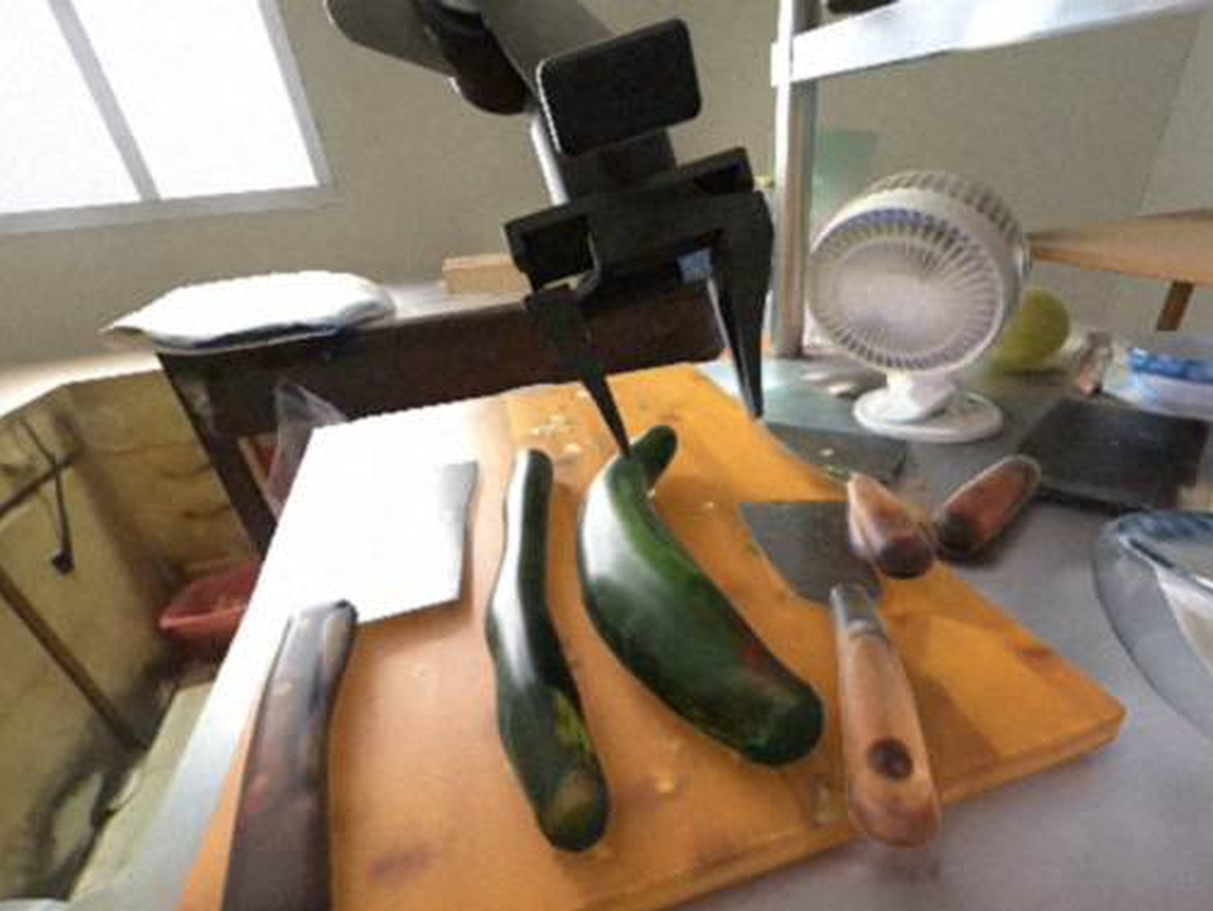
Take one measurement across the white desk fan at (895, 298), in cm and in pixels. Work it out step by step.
True size: about 14.9 cm
Edges: (804, 281), (1012, 322)
Apparent size = sqrt((1012 - 804)^2 + (322 - 281)^2) = 212 px
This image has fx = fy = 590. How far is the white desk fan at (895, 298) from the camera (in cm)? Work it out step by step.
Distance = focal length * true size / apparent size = 590 * 14.9 / 212 = 41.5 cm
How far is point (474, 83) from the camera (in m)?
0.256
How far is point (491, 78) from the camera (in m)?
0.251
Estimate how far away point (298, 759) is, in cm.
20.7
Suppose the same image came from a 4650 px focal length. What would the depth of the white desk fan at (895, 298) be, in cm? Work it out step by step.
Distance = focal length * true size / apparent size = 4650 * 14.9 / 212 = 326.8 cm
